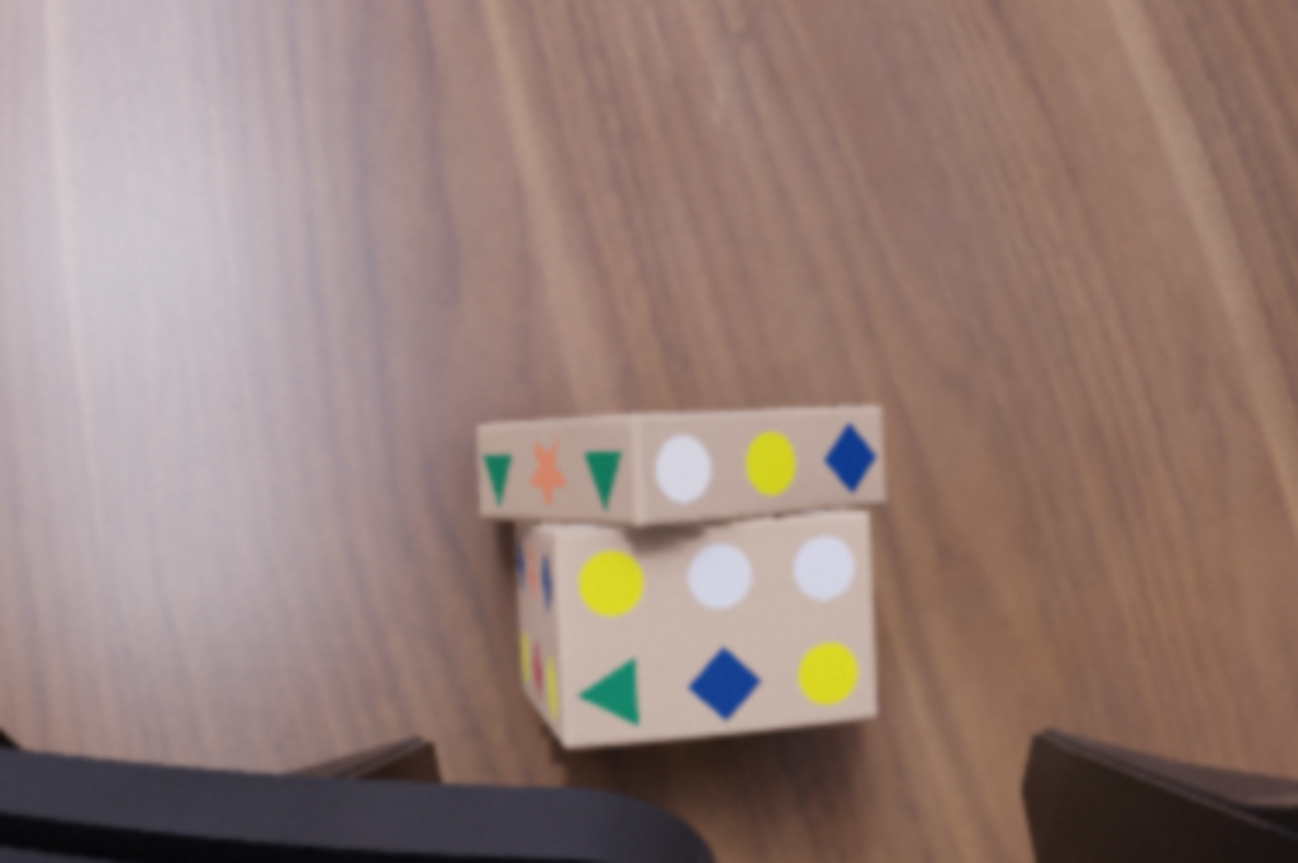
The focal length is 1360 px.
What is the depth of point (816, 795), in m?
0.276
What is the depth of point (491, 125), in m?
0.313
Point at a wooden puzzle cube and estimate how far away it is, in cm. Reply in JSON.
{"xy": [626, 598], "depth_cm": 22.2}
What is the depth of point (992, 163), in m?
0.341
